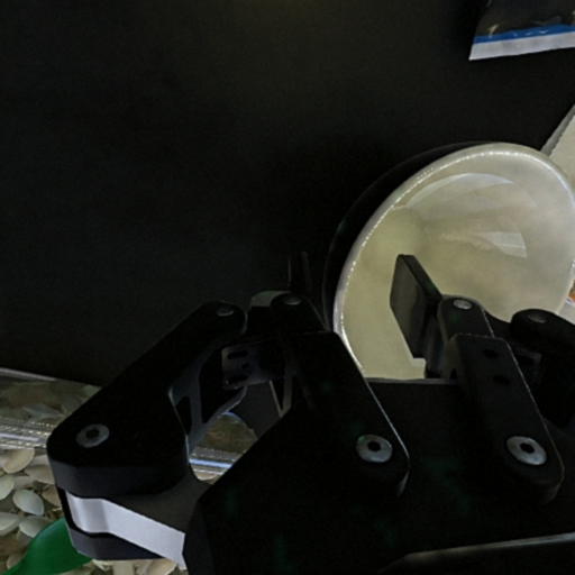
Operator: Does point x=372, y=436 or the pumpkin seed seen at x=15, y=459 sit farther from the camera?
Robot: the pumpkin seed seen at x=15, y=459
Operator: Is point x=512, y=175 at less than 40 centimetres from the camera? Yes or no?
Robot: yes
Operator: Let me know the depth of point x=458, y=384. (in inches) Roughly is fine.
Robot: approx. 4 inches
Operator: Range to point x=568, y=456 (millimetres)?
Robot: approx. 81 millimetres
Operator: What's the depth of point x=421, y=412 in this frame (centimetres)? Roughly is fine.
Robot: approx. 9 centimetres
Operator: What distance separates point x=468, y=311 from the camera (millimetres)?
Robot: approx. 121 millimetres
